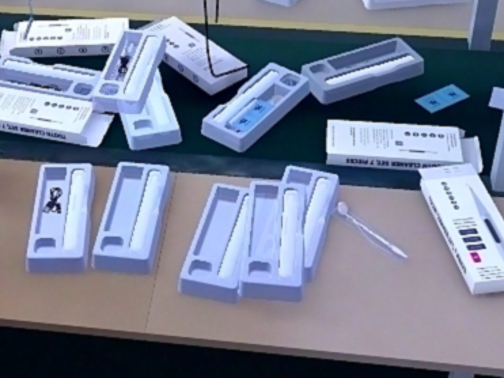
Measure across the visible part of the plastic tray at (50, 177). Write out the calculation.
Real span ≈ 9.9 cm
Edges: (32, 215), (89, 221)
Apparent span = √((89 - 32)² + (221 - 215)²) = 57 px
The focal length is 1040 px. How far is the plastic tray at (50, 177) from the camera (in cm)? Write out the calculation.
Distance = focal length · real span / apparent span = 1040 · 9.9 / 57 = 180.6 cm
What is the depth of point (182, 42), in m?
2.185
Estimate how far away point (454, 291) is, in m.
1.645
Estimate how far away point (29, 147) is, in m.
1.973
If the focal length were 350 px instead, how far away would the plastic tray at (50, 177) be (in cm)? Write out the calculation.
Distance = focal length · real span / apparent span = 350 · 9.9 / 57 = 60.8 cm
